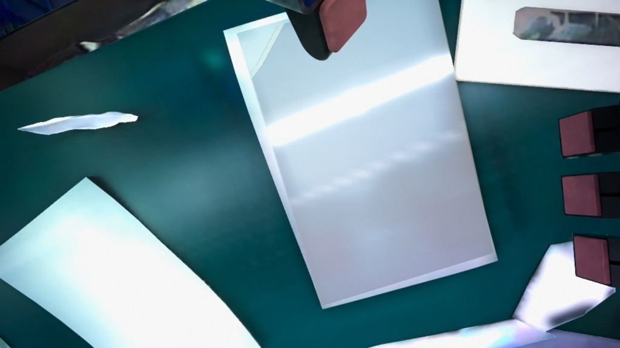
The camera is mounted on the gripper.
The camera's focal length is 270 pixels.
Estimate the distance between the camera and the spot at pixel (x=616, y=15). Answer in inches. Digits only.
9.0
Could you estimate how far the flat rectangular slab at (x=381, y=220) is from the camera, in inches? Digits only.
9.0
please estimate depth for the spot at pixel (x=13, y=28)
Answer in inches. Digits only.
30.2
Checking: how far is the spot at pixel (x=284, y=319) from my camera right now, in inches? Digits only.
10.2
